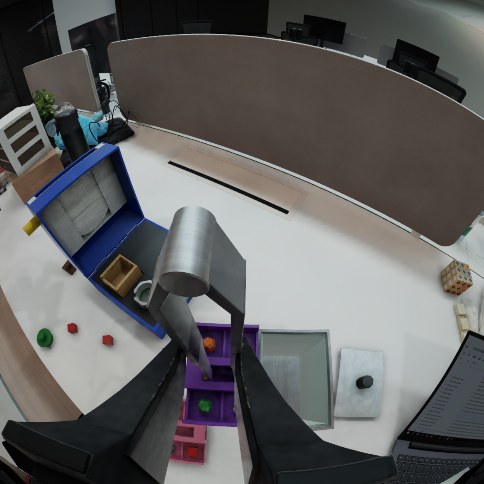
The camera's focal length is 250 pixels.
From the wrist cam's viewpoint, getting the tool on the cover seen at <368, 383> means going down.
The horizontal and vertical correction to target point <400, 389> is 0.29 metres to the right and 0.28 metres down.
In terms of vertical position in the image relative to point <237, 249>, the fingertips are further down.
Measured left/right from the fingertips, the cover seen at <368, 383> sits 0.21 metres to the right.
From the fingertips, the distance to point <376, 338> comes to 0.40 metres.
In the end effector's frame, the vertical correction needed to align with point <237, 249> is 0.12 metres down.
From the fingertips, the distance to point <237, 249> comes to 0.39 metres.
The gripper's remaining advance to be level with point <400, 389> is 0.11 metres.
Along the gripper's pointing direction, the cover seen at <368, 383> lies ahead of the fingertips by 0.12 metres.
